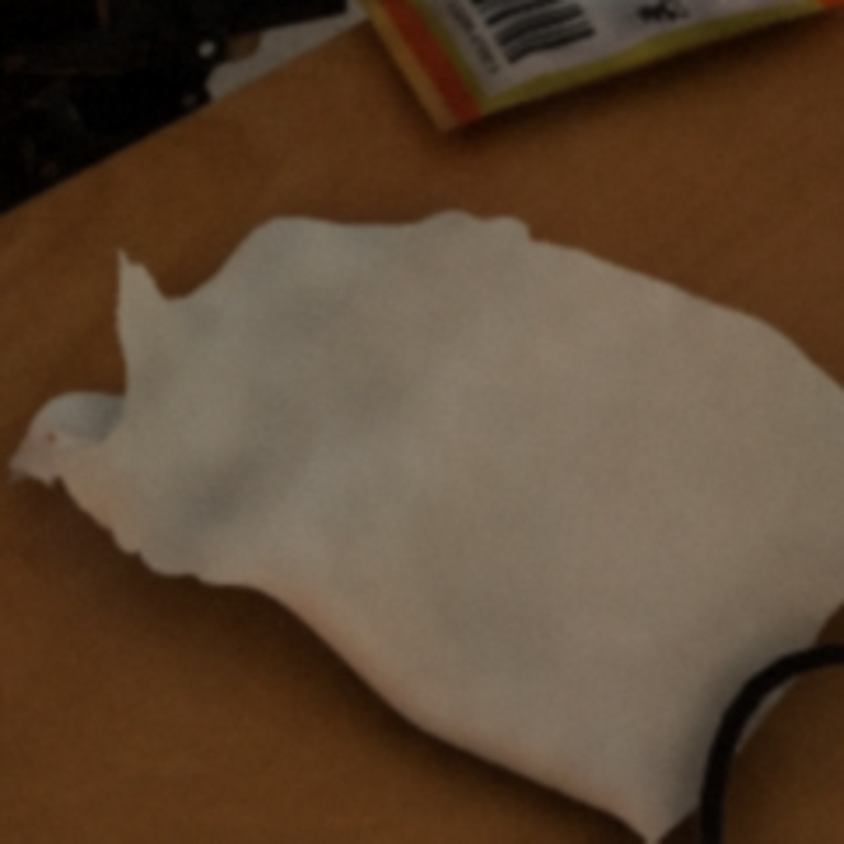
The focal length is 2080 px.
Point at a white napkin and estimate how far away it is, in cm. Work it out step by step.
Position in the image: (688, 495)
Edge pixels: (364, 679), (610, 262)
Size in the image = sqrt((610 - 364)**2 + (679 - 262)**2) = 484 px
True size ~ 10.2 cm
Depth = focal length * true size / size in the image = 2080 * 10.2 / 484 = 43.8 cm
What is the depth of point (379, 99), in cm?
56.4
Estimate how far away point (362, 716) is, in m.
0.43
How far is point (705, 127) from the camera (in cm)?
54.6
